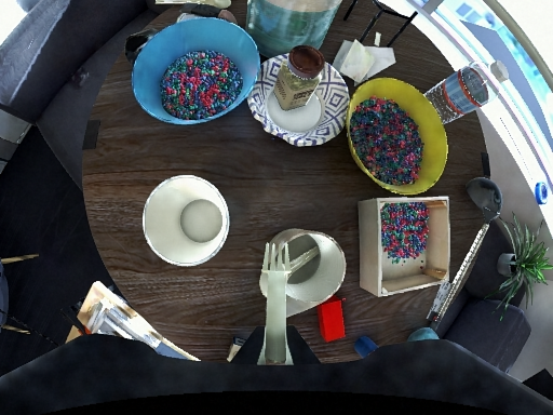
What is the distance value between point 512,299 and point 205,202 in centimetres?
157.8

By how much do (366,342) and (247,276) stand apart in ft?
0.693

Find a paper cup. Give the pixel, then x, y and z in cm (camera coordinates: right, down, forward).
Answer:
(198, 208), at (-10.6, 0.1, 34.8)

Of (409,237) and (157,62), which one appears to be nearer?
(157,62)

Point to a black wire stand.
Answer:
(365, 34)

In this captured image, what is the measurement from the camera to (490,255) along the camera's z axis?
36.92 inches

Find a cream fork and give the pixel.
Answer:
(278, 332)

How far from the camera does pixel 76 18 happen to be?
0.722 metres

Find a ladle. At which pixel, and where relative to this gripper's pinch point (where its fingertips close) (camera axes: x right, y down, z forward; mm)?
[487,199], offset (364, -76, 232)

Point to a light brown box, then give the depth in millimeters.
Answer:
(395,264), 384 millimeters

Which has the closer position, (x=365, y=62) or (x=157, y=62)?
(x=157, y=62)

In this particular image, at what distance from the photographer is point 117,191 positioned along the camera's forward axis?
34.2cm

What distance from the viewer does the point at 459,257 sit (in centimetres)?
40.9

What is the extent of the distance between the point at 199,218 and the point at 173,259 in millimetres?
110

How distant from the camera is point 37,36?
24.61 inches

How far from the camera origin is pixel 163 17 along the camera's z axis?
1.189 ft

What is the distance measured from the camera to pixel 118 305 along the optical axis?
0.561 meters

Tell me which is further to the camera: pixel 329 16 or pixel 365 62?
pixel 365 62

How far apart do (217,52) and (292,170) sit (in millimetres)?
221

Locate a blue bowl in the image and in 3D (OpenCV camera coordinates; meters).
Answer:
(201,89), at (-0.109, -0.172, 0.347)

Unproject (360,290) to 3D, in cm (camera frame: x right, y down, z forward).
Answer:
(12.9, 12.8, 38.0)

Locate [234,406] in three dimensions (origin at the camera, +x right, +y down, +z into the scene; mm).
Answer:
(-3, 14, 15)

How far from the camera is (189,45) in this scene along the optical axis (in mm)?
340
